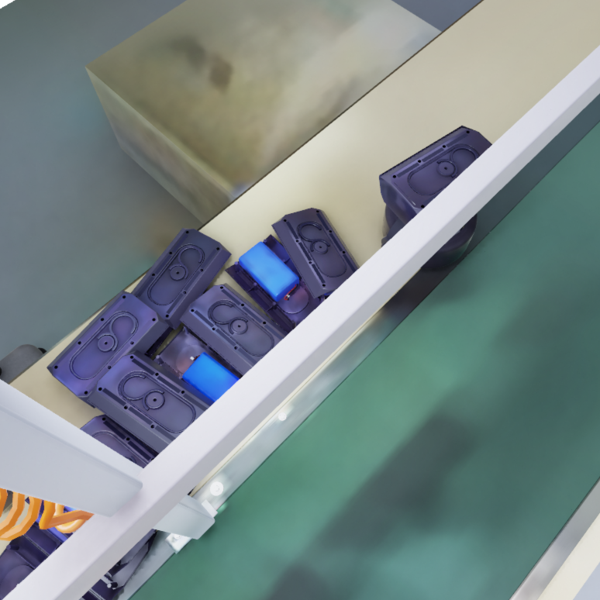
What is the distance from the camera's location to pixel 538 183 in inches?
44.02

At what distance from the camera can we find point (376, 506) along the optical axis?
88.2cm

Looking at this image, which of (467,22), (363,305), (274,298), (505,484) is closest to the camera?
(363,305)

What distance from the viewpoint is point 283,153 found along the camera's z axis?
1605mm

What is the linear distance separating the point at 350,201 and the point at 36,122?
5.191ft

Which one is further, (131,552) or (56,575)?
(131,552)

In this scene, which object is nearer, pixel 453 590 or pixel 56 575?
pixel 56 575

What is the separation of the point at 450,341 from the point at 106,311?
22.27 inches

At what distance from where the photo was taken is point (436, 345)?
986mm

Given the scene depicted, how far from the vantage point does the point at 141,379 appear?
885 mm

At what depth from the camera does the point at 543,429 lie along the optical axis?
926 mm

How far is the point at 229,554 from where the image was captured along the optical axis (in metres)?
0.858

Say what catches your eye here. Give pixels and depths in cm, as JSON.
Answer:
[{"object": "dark rectangular casing", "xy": [94, 353], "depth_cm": 92.1}]

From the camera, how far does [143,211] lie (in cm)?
199.2

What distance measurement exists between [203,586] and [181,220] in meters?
1.343

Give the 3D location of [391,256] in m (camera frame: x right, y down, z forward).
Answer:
(0.089, -0.042, 0.575)

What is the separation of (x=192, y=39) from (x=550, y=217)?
49.15 inches

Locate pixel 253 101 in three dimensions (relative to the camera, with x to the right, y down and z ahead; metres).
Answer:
(-0.136, -0.576, 1.685)
